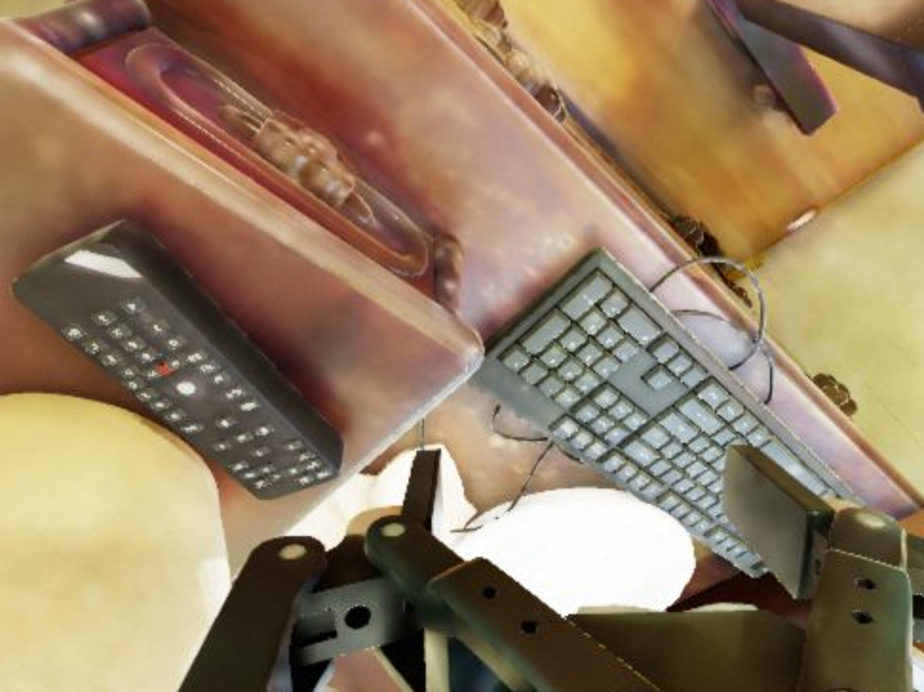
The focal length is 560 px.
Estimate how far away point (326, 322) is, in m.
0.266
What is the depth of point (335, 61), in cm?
30.6
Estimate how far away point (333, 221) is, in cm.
27.3
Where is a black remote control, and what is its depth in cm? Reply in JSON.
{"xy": [269, 447], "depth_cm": 28.1}
